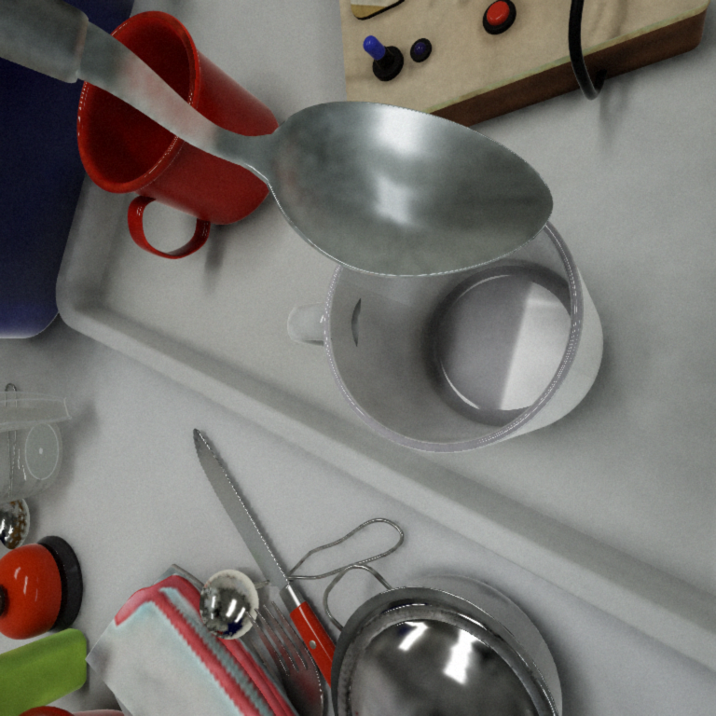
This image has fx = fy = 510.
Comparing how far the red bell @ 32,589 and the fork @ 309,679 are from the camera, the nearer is the fork.
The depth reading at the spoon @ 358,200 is 11.3 cm.
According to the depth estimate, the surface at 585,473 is 21.6 cm from the camera.
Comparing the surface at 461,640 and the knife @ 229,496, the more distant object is the knife @ 229,496.
